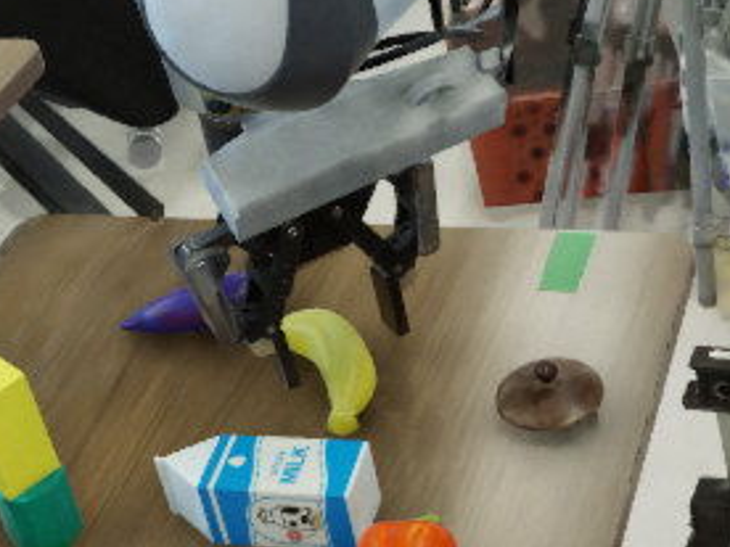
What distance separates the milk carton seen at (212, 495) from the camera, in centimetres? Answer in a sentence.
I'd say 78.1 centimetres.

What is the distance between the camera and the teal green block seen at (40, 511), in centimetres? Tell me briefly.
Depth: 79.9 centimetres.

Depth estimate for the brown disc seen at (530, 405), please. Report lengths in centimetres. Tell me briefly.
Roughly 82.3 centimetres from the viewpoint.

I'm checking: the spot at (334, 469) further than 36 centimetres from the camera?
Yes

